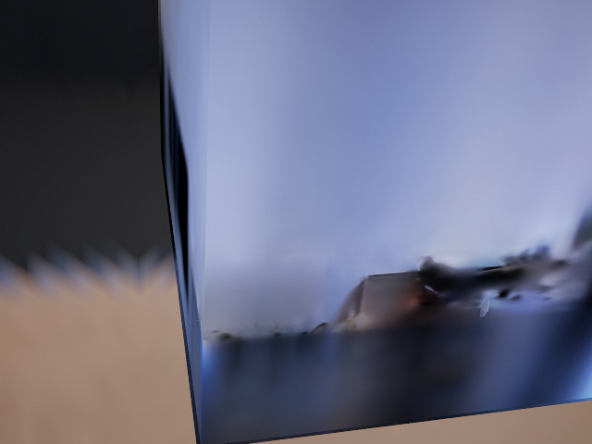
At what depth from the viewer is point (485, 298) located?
3344 mm
